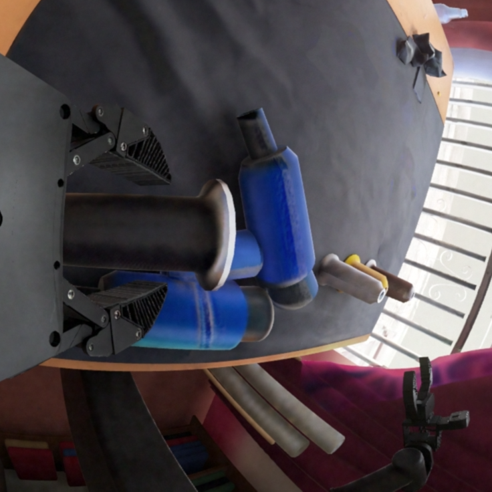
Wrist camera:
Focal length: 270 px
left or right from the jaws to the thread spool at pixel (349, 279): Right
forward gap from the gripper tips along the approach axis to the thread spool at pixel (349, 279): 24.1 cm
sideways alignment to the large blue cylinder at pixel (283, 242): Right by 9.2 cm
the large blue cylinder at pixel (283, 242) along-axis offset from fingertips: 10.5 cm
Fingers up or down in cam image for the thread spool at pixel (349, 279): Down
